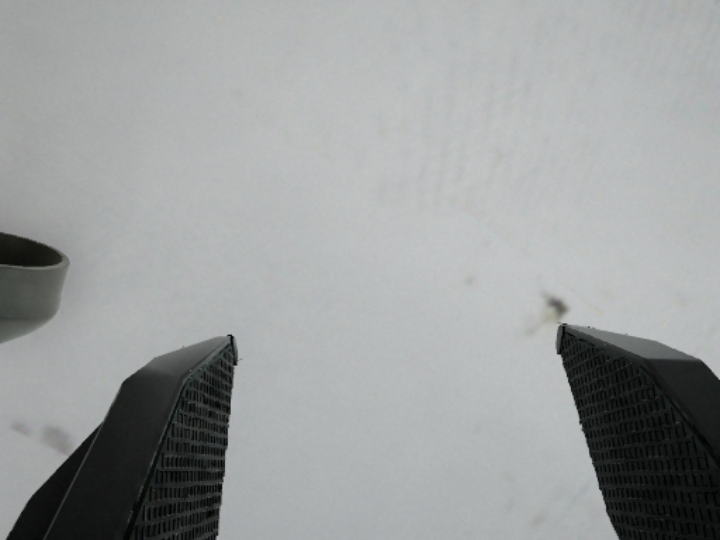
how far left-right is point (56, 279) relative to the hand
7.6 cm left
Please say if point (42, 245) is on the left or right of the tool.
left
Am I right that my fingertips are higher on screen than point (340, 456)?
yes
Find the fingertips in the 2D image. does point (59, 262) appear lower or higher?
higher
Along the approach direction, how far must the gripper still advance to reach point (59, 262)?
5.1 cm
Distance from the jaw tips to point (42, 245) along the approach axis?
5.8 cm
